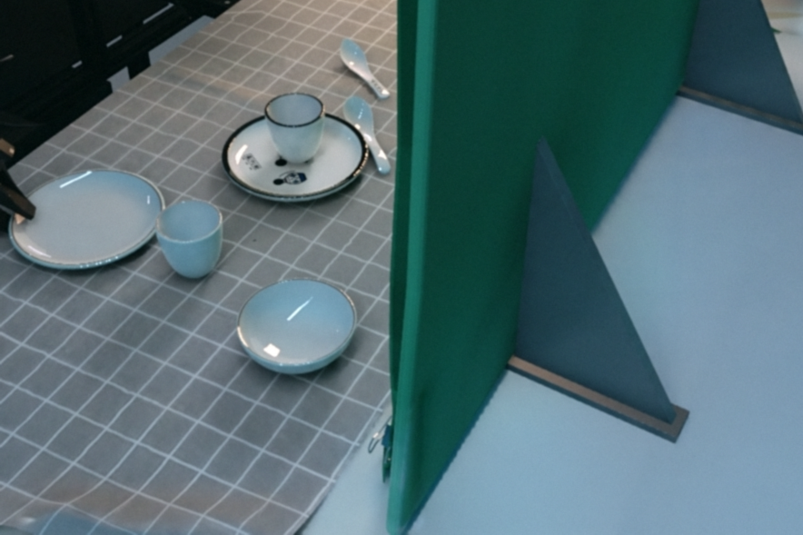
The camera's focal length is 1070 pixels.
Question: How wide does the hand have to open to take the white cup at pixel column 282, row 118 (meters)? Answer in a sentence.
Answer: It measures about 0.07 m.

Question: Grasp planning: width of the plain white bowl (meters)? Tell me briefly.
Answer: Maybe 0.13 m.

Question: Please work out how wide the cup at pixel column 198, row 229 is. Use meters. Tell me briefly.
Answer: 0.07 m

